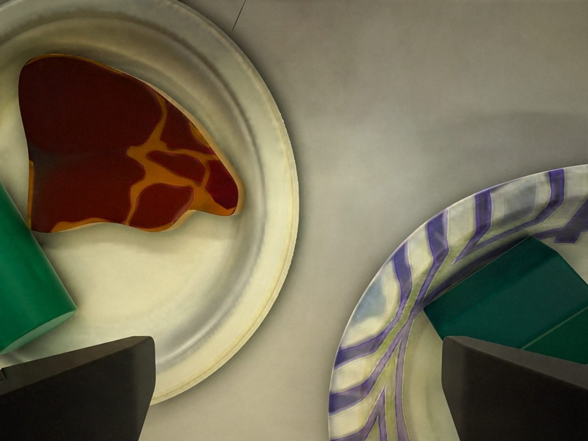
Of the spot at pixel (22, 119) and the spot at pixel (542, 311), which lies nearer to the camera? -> spot at pixel (542, 311)
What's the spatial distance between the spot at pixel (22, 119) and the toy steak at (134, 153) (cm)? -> 4.6
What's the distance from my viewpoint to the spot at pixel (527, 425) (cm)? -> 7.5
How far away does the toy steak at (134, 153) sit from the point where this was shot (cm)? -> 19.1
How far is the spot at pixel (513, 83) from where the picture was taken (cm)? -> 18.6
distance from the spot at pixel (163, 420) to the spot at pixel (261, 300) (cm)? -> 6.7
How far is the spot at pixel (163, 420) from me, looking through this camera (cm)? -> 20.9
